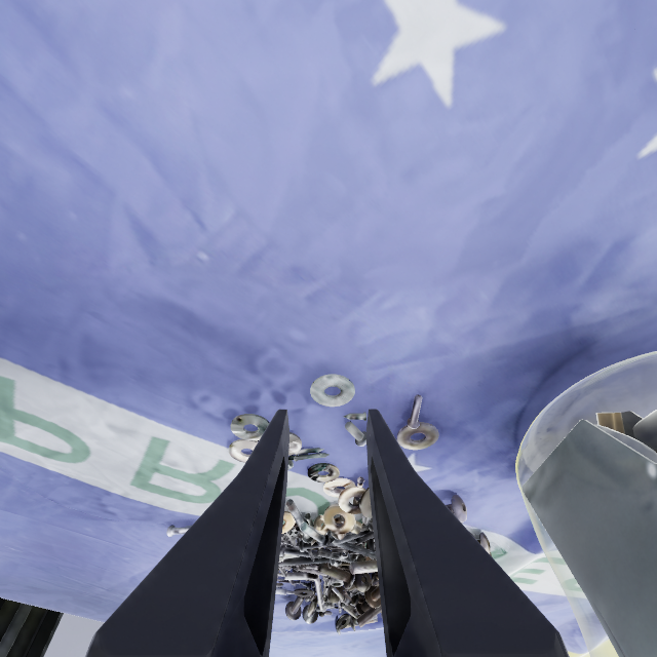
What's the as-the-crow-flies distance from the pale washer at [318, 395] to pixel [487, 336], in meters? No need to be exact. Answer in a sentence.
Measured point to point, the pale washer at [318, 395] and pixel [487, 336] are 0.06 meters apart.
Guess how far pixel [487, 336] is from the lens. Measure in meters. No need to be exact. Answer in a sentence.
The depth of pixel [487, 336] is 0.13 meters.
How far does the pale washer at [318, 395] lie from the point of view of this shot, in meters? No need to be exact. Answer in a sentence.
From the lens, the pale washer at [318, 395] is about 0.14 meters away.
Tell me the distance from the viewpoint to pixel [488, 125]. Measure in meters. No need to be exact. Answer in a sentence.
Measured from the camera, pixel [488, 125] is 0.09 meters away.
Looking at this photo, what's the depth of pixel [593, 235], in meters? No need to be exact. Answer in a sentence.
The camera is separated from pixel [593, 235] by 0.11 meters.
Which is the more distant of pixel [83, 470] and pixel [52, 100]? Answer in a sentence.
Comparing how far pixel [83, 470] and pixel [52, 100] are from the camera, the farther is pixel [83, 470].
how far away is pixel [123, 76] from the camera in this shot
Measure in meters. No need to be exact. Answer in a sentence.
The depth of pixel [123, 76] is 0.08 meters.
